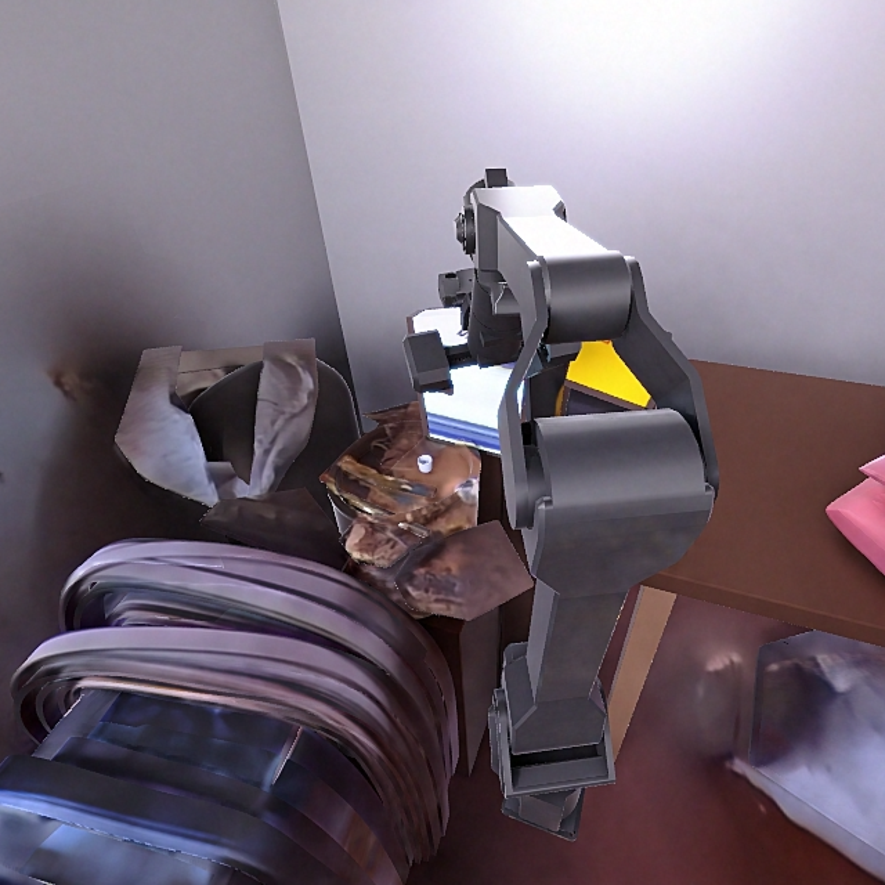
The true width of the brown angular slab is 16.2cm.
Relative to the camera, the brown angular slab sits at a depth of 65.9cm.
